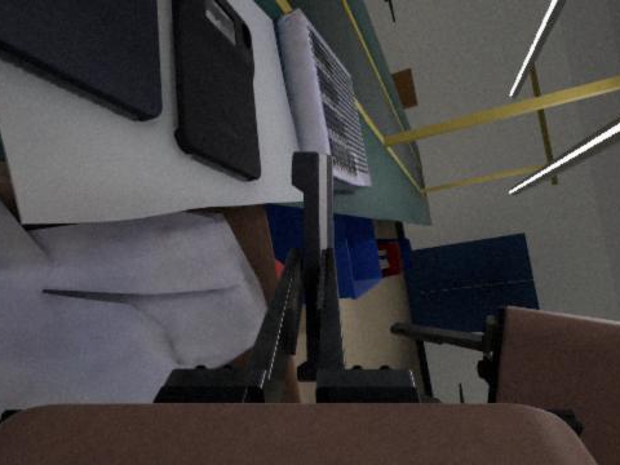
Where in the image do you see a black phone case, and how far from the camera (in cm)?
[225, 129], 35.6 cm

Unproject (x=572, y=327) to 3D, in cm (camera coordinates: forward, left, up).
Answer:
(25.4, -20.7, -7.4)

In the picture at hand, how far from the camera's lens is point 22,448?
0.076 m

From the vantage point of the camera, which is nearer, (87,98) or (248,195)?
(87,98)

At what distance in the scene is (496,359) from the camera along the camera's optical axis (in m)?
0.286

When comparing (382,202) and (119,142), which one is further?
(382,202)

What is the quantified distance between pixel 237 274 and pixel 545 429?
15.21 inches

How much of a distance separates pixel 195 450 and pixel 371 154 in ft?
3.914

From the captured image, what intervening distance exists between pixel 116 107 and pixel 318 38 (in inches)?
18.67

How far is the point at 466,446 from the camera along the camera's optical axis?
0.225ft

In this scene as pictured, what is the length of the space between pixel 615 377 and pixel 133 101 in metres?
0.401

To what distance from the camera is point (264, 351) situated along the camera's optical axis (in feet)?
0.367

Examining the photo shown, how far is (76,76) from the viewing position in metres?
0.220

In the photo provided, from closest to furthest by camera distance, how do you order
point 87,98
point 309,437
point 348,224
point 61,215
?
1. point 309,437
2. point 61,215
3. point 87,98
4. point 348,224

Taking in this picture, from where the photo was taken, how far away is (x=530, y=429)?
0.232ft

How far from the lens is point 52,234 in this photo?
10.90 inches

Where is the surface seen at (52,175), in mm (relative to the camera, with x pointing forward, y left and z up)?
(210, 146, 33)

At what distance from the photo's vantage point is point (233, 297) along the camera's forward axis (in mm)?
429
